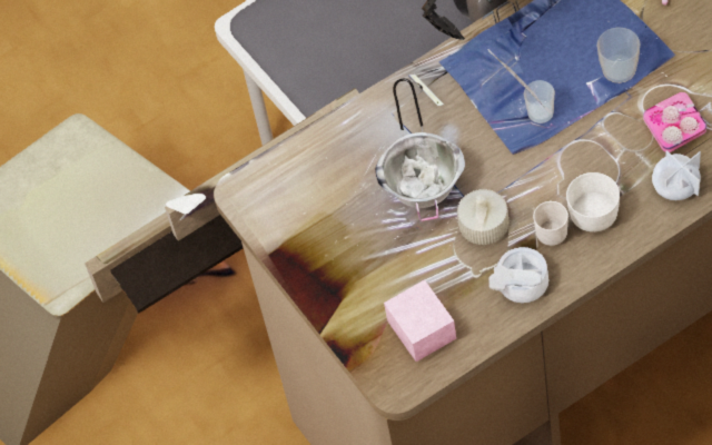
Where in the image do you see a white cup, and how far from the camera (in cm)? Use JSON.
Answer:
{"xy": [602, 200], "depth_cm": 410.6}

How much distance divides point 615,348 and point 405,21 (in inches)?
30.66

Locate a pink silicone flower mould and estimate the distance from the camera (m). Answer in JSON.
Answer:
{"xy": [656, 125], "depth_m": 4.162}

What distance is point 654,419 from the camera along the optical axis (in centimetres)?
470.3

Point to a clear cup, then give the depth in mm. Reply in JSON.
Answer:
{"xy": [621, 41], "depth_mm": 4220}

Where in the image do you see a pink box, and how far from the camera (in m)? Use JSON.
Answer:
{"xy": [413, 307], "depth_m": 3.976}

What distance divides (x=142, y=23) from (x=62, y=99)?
9.63 inches

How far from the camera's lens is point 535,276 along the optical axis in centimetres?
399.7

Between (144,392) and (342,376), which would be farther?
(144,392)

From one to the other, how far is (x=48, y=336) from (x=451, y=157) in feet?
2.851

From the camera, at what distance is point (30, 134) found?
5197 millimetres

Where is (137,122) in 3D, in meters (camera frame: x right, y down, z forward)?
(-0.455, -0.207, 5.183)

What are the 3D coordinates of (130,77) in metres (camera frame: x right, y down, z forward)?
(-0.474, -0.306, 5.245)

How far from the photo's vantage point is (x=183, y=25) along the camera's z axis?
5301 mm

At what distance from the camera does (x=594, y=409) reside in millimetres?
4727

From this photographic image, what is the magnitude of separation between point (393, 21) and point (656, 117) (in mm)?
686

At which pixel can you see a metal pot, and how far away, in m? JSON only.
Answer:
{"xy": [437, 147], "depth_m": 4.151}

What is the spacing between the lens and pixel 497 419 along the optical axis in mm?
4233

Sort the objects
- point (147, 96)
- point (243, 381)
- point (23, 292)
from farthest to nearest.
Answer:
point (147, 96) > point (243, 381) > point (23, 292)

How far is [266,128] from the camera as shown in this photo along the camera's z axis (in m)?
5.012

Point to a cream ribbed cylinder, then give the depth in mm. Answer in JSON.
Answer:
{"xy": [483, 217], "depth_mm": 4060}

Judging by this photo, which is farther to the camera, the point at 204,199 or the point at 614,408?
the point at 614,408

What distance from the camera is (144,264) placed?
429.6 centimetres
